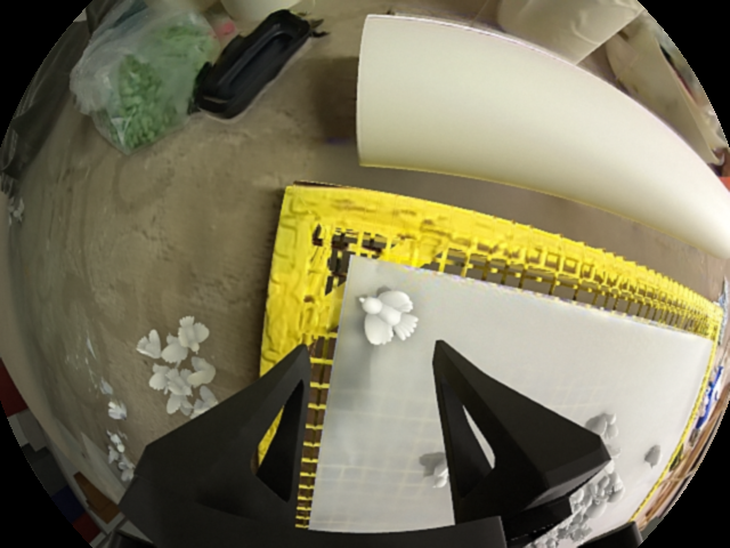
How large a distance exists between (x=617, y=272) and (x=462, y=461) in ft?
0.573

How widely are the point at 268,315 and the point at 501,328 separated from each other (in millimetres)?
137

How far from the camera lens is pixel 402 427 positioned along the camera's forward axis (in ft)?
0.497

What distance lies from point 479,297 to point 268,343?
0.406ft

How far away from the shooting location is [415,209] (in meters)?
0.138

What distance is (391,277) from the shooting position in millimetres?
142

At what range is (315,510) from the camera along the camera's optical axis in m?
0.152

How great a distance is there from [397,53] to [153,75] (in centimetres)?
27.5

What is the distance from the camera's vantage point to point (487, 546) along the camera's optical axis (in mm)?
21

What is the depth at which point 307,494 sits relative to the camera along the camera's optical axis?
0.152 m

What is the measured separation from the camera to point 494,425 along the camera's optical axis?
0.049 m

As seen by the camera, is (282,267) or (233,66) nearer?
(282,267)

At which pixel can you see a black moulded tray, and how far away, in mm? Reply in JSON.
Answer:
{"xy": [237, 79], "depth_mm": 184}

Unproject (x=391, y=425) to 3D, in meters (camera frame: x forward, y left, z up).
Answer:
(0.151, -0.017, -0.097)

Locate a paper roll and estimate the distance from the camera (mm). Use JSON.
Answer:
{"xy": [493, 123], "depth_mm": 100}

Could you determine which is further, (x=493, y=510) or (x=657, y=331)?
(x=657, y=331)

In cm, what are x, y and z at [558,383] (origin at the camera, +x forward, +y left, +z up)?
(14.5, -14.0, -7.9)

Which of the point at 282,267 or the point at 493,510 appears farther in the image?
the point at 282,267

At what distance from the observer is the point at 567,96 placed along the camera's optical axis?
0.084 meters
